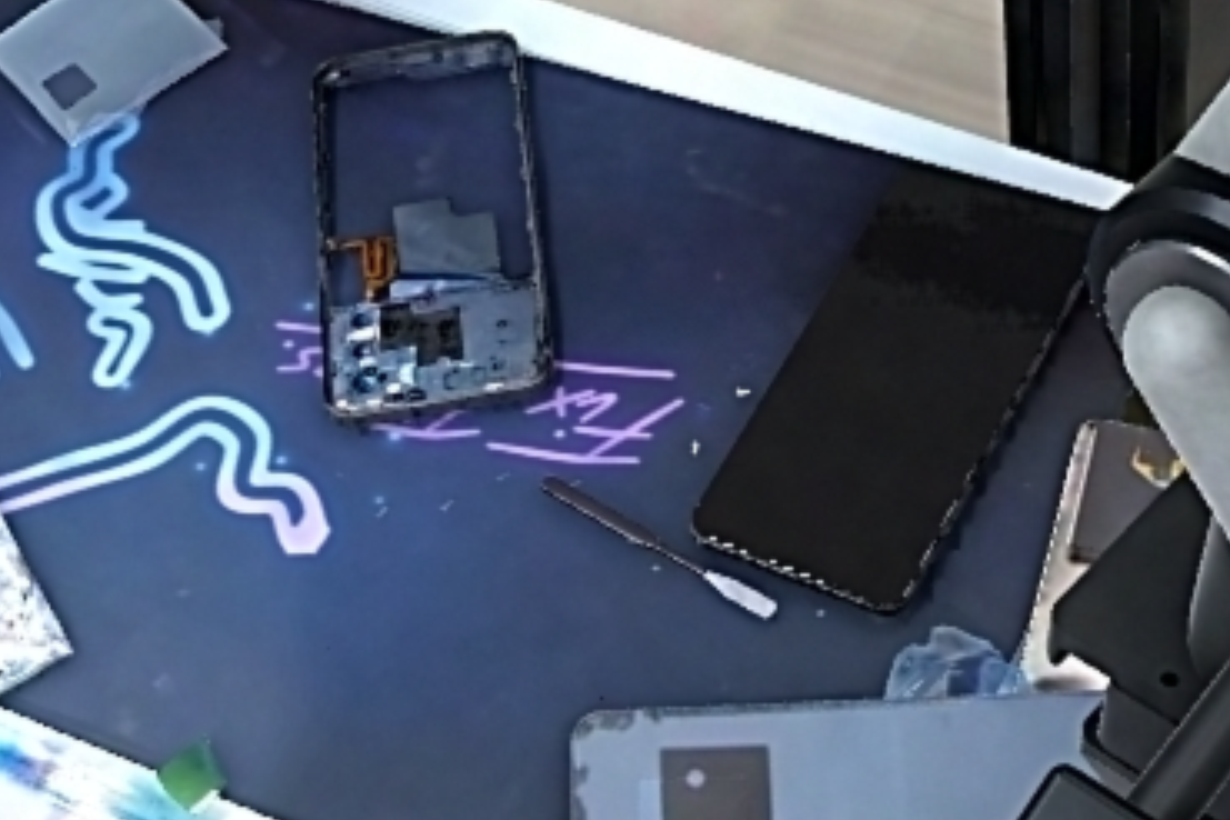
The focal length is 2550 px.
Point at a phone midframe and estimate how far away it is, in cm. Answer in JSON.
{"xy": [455, 318], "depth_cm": 84.7}
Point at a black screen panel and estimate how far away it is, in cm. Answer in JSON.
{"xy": [955, 295], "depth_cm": 82.1}
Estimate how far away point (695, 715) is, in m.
0.72
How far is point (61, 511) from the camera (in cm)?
82.1
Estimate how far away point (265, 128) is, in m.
0.92
